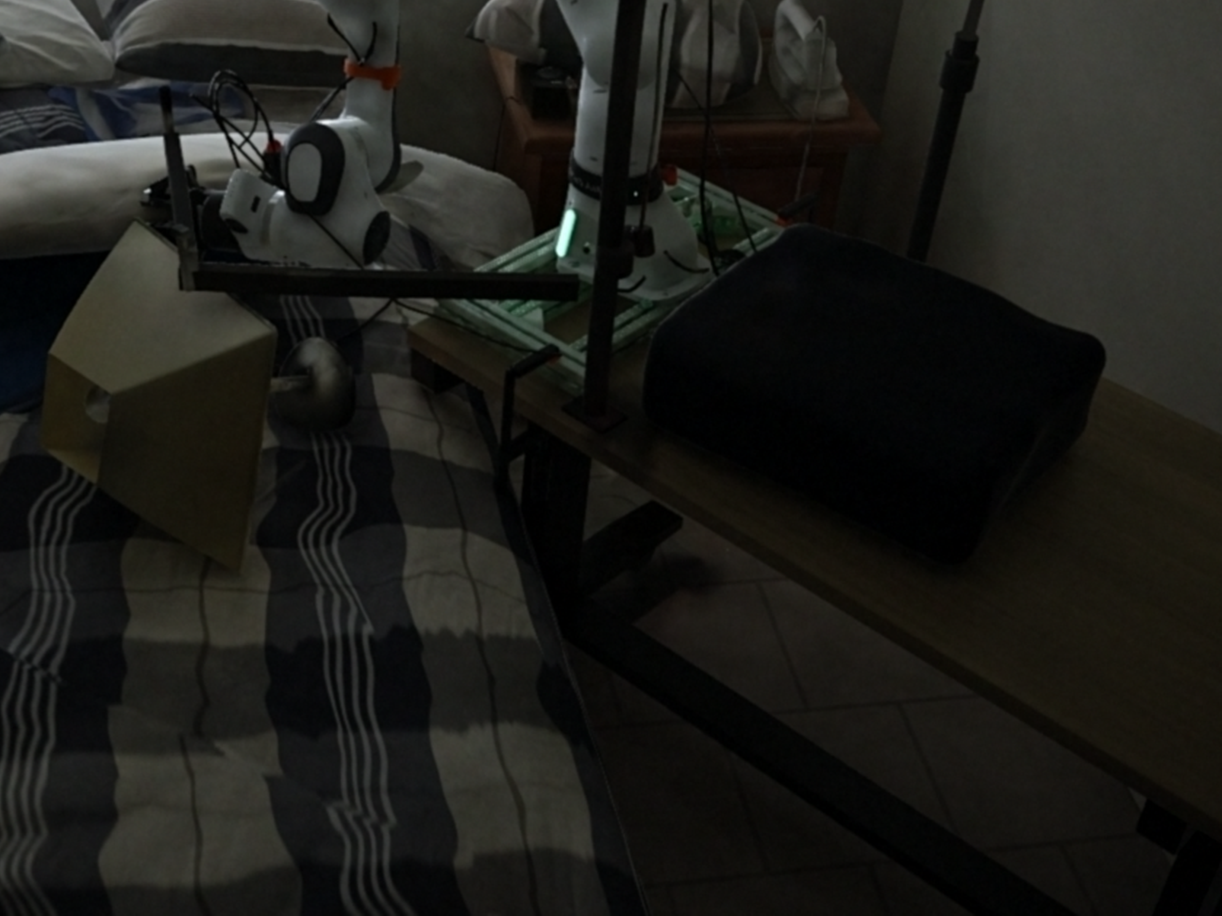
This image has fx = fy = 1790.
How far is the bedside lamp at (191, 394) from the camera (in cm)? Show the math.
Actual size ≈ 25.6 cm
Edges: (122, 504), (249, 306)
Apparent size = sqrt((249 - 122)^2 + (504 - 306)^2) = 235 px
Depth = focal length * actual size / apparent size = 1790 * 25.6 / 235 = 195.0 cm
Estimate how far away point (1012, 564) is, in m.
2.06
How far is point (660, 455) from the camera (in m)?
2.18
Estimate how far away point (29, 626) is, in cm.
194.5
